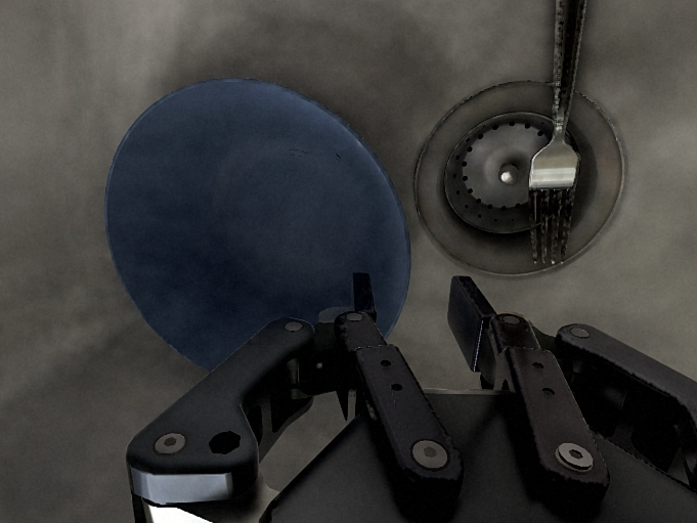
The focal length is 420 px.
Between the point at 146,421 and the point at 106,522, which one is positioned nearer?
the point at 106,522

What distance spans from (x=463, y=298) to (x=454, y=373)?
0.15 m

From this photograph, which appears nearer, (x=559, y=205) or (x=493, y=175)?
(x=559, y=205)

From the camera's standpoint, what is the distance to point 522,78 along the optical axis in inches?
8.94

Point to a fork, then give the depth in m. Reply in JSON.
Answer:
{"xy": [562, 158], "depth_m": 0.239}

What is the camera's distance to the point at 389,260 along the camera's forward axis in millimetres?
245

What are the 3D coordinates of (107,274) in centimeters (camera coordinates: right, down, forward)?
(-17.2, 1.0, 30.2)

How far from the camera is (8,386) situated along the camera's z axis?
9.35 inches

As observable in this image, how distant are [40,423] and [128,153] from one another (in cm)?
15.4

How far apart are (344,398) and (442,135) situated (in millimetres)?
176

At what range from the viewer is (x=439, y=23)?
8.87 inches

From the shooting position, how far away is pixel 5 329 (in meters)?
0.25

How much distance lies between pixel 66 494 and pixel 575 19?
33.7 cm

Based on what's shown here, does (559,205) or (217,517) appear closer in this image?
(217,517)

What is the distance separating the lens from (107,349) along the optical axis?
287 mm

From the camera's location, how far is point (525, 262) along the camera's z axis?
26.1cm

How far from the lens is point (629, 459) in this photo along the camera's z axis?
0.08 meters

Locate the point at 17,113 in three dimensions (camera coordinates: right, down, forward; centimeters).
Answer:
(-17.0, -7.6, 22.0)
